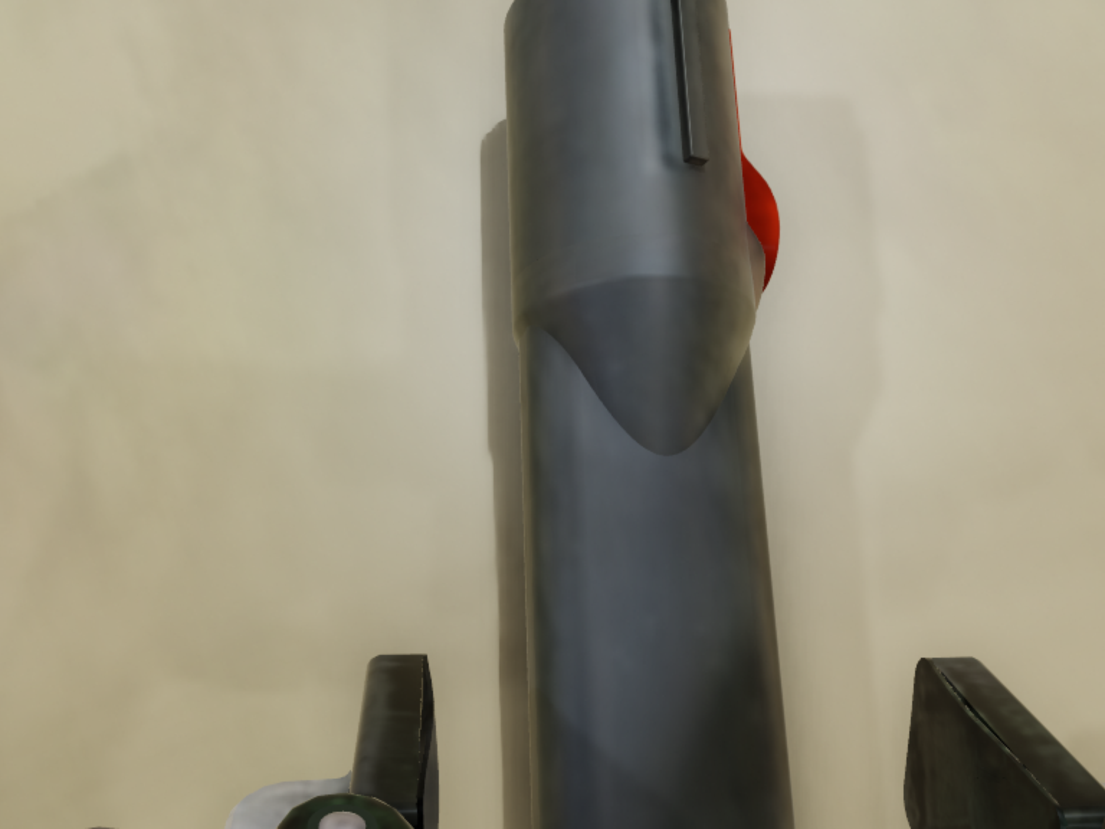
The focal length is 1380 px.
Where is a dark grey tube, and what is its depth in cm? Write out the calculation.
Pixel: (628, 307)
Opposite edges: (520, 418), (756, 411)
Size in pixels = √((756 - 520)² + (418 - 411)²) = 236 px
True size ≈ 3.2 cm
Depth = focal length · true size / size in pixels = 1380 · 3.2 / 236 = 18.7 cm
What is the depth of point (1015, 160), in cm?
22.5
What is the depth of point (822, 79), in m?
0.23
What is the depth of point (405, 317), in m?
0.21
